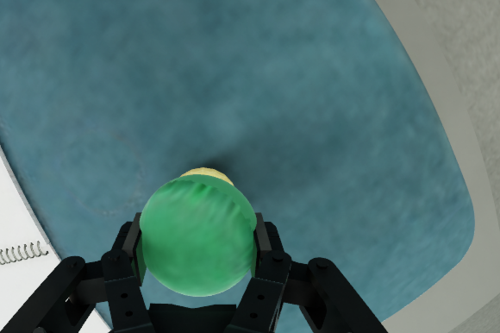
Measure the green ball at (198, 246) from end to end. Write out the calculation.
Physical span ≈ 5.9 cm
Edges: (198, 174), (198, 296)
Span in the image = 296 - 174 = 122 px
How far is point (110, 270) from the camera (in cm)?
12.5
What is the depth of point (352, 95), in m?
0.209
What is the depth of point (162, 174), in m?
0.239
